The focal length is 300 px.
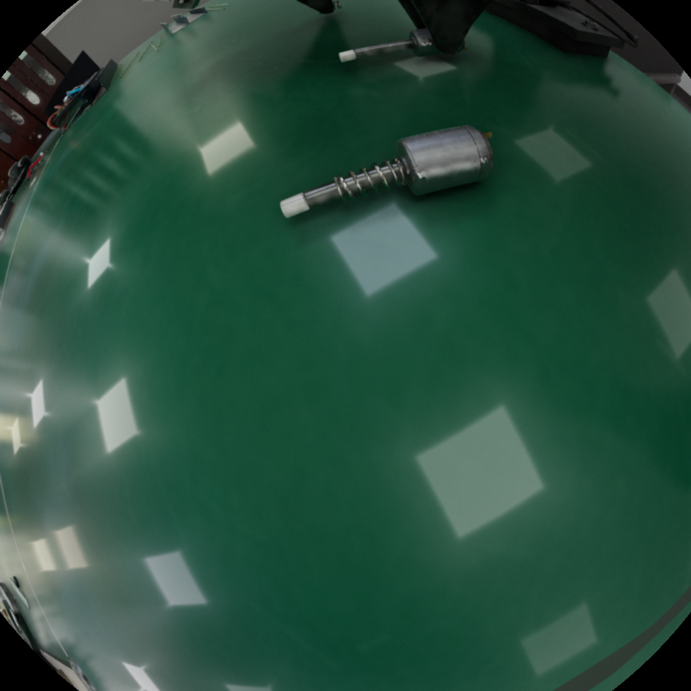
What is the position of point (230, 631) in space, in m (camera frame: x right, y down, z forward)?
(-0.053, 0.131, 0.086)

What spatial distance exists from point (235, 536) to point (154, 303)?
0.12 meters

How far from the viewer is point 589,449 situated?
7.4cm

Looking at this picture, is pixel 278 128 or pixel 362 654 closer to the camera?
pixel 362 654

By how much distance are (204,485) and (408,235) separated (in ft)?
0.42

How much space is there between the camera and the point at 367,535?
0.284 ft

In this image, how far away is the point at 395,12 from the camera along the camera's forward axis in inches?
6.54

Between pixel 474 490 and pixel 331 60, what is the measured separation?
0.27 m

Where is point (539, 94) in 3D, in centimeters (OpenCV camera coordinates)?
(11.7, -15.1, 10.8)

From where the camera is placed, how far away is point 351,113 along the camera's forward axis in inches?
5.11

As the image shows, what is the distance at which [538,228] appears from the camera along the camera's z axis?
0.09 meters

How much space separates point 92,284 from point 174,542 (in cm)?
17.4

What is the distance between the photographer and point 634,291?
0.08 meters

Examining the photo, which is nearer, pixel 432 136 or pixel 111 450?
pixel 432 136

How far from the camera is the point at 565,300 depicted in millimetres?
87

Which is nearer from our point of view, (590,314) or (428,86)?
(590,314)

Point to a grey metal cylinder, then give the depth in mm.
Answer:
(443, 163), 88 mm

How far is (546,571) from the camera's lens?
6.7cm
